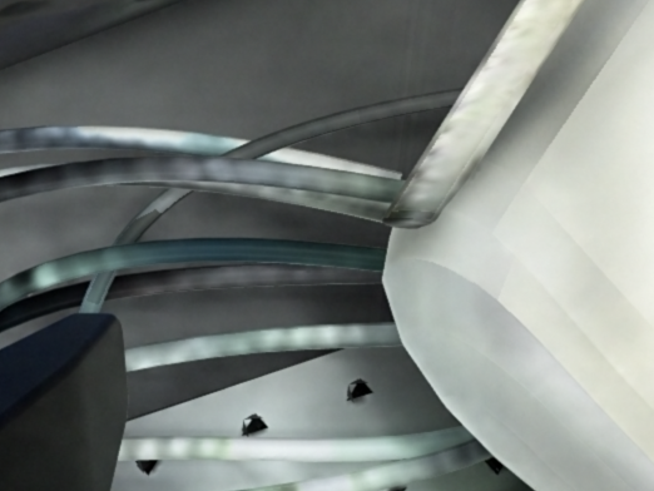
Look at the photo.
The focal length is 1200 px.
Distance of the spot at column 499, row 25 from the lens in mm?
285
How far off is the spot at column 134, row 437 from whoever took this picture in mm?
278
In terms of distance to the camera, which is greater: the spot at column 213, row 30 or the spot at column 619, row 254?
spot at column 213, row 30
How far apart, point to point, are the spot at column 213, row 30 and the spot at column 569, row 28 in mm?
119
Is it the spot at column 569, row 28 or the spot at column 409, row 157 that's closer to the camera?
spot at column 569, row 28
